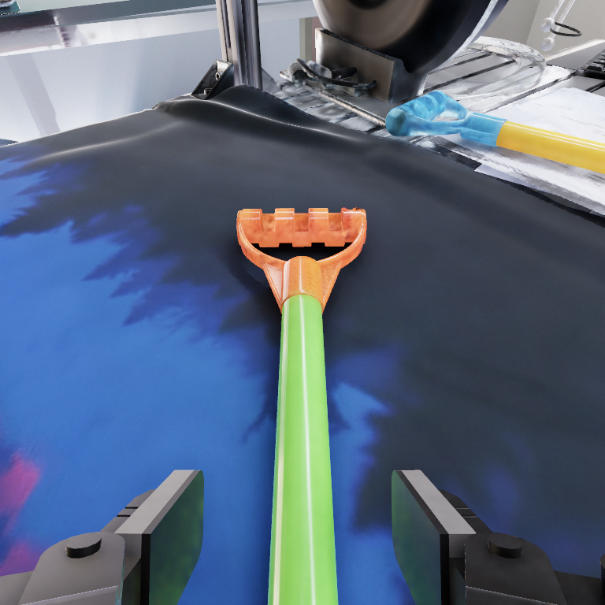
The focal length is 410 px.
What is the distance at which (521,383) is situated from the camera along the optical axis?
0.604 feet

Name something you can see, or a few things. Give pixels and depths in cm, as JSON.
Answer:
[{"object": "orange-green shovel", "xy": [307, 512], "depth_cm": 12.0}, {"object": "blue-yellow shovel", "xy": [576, 150], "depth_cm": 29.6}]

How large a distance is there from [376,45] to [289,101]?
0.103 meters

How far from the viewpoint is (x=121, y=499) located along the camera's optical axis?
0.150 meters

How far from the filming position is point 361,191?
307 mm

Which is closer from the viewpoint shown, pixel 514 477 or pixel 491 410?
pixel 514 477

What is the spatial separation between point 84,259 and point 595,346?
0.927 feet

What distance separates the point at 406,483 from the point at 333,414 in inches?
3.06

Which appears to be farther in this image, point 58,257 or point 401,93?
point 401,93

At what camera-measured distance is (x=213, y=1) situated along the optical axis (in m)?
1.035

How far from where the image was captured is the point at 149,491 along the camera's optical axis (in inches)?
4.01

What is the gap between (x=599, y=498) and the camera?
5.85 inches

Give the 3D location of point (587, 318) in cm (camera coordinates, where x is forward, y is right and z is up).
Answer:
(21.2, 14.6, -0.8)

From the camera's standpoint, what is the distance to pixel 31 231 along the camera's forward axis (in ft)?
0.896

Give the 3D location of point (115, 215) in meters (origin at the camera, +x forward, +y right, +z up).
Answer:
(0.286, -0.130, 0.060)

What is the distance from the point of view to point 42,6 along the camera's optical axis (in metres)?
0.882

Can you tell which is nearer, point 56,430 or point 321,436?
point 321,436

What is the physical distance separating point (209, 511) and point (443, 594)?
9.7 centimetres
